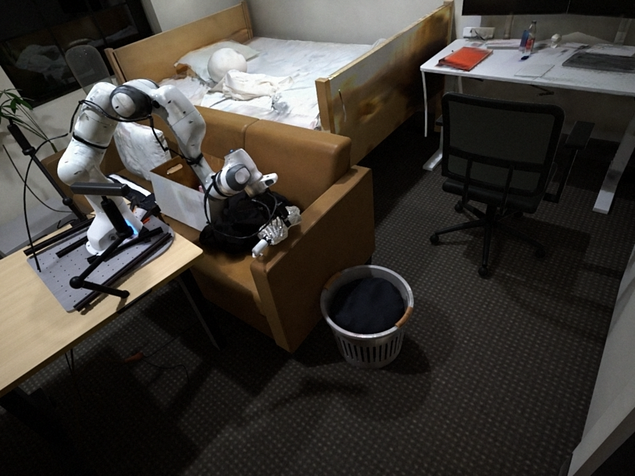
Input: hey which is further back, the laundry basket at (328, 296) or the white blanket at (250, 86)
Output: the white blanket
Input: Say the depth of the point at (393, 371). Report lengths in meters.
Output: 1.82 m
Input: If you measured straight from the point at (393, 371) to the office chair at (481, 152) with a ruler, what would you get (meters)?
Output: 1.11 m
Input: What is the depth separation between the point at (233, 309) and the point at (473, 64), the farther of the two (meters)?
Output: 0.48 m
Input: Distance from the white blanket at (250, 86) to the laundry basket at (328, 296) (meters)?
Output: 1.72 m
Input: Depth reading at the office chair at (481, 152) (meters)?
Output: 1.81 m
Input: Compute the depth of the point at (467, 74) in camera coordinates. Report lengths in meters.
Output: 2.39 m
